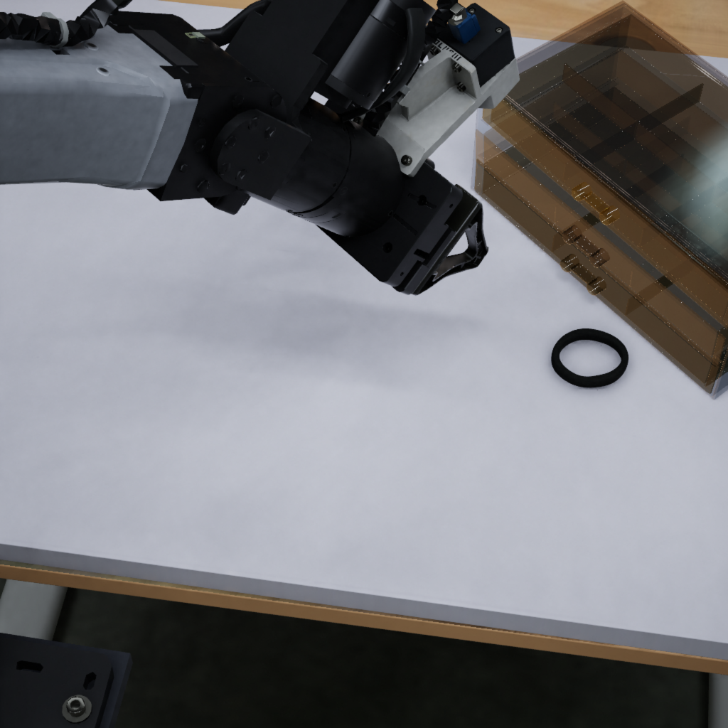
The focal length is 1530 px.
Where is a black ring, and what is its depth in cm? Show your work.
Position in the image: (565, 374)
Endpoints: (551, 357), (628, 357)
Apparent size = 628 - 551 = 77 px
True size ≈ 4.9 cm
Distance from the camera = focal length · true size / apparent size = 1530 · 4.9 / 77 = 97.4 cm
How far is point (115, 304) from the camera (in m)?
1.021
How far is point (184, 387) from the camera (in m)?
0.980
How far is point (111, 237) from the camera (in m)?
1.057
